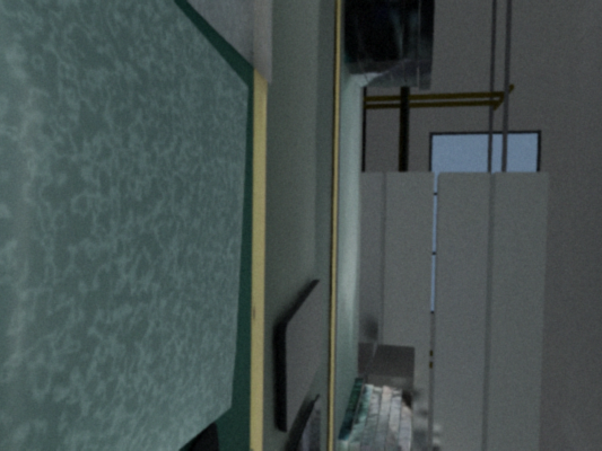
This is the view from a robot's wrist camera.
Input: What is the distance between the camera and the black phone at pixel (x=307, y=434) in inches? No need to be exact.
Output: 25 inches
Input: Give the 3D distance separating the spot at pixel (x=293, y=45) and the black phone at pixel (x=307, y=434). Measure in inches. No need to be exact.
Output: 17 inches
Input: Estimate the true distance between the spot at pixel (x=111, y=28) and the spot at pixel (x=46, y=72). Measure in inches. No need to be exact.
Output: 2 inches
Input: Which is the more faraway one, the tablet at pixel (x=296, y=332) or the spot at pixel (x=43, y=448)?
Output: The tablet at pixel (x=296, y=332)
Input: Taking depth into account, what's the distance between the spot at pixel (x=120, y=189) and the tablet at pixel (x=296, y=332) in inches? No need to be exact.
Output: 15 inches
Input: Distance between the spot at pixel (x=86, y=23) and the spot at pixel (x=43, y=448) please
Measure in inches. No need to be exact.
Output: 6 inches
